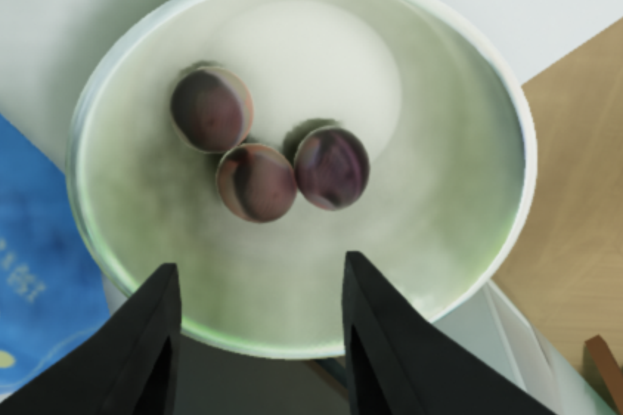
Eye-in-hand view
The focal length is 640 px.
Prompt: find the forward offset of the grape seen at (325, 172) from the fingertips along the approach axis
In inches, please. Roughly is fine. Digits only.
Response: 3

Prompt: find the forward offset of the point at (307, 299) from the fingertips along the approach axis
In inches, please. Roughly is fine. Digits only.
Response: 2

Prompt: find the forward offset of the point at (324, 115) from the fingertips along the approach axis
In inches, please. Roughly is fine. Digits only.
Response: 4

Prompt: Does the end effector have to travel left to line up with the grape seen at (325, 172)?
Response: Nope

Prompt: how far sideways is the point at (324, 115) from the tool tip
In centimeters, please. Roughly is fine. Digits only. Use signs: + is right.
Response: 2

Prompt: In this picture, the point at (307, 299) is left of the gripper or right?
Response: right

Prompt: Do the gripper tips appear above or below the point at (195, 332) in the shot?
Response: Above

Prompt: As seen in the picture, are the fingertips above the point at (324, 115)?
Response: Nope

